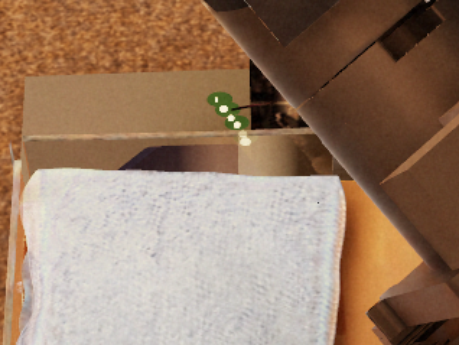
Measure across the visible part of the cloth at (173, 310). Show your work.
Physical size ≈ 10.3 cm
Endpoints: (23, 307), (337, 314)
Size in pixels = √((337 − 23)² + (314 − 307)²) = 314 px
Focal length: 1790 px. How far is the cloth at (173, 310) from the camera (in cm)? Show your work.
Depth = focal length × physical size ÷ size in pixels = 1790 × 10.3 ÷ 314 = 58.7 cm
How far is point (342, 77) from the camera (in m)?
0.449
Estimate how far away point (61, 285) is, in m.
0.584
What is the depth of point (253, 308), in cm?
57.8
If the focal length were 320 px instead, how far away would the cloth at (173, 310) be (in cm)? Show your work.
Depth = focal length × physical size ÷ size in pixels = 320 × 10.3 ÷ 314 = 10.5 cm
